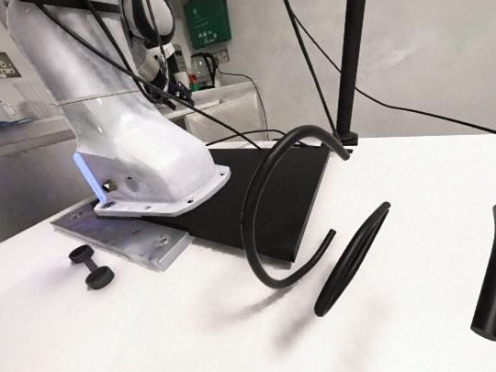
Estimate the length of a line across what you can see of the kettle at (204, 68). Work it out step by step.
Actual size ≈ 19.0 cm
Endpoints: (191, 70), (215, 68)
Apparent size = √((215 - 191)² + (70 - 68)²) = 24 px
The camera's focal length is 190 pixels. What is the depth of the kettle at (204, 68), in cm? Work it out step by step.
Depth = focal length × actual size / apparent size = 190 × 19.0 / 24 = 150.4 cm
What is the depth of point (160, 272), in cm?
19.6
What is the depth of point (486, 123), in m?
1.17
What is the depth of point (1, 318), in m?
0.18
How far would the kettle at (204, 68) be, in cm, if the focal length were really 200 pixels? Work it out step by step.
Depth = focal length × actual size / apparent size = 200 × 19.0 / 24 = 158.3 cm
